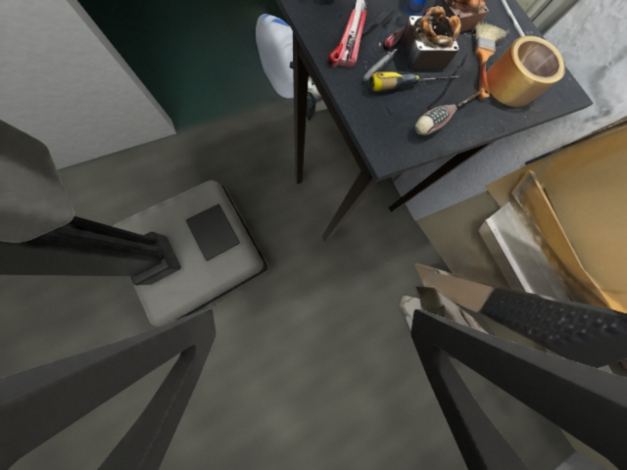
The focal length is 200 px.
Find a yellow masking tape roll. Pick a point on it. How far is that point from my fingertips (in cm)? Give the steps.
Where the fingertips would meet: at (313, 322), depth ≈ 9.1 cm
Yellow masking tape roll: at (522, 70), depth ≈ 34.3 cm
Forward = object depth - fingertip depth = 34.3 - 9.1 = 25.2 cm
Right of the fingertips ≈ 35.9 cm
Down from the fingertips ≈ -32.1 cm
Total distance = sqrt(forward^2 + right^2 + down^2) = sqrt(25.2^2 + 35.9^2 + (-32.1)^2) = 54.4 cm
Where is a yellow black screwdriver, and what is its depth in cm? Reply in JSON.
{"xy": [407, 80], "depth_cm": 36.0}
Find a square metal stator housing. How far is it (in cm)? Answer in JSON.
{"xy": [430, 51], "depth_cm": 35.5}
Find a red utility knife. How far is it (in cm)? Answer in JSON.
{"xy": [354, 32], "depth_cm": 38.1}
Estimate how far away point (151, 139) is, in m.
1.089
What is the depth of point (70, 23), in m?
0.623
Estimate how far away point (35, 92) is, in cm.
73.2
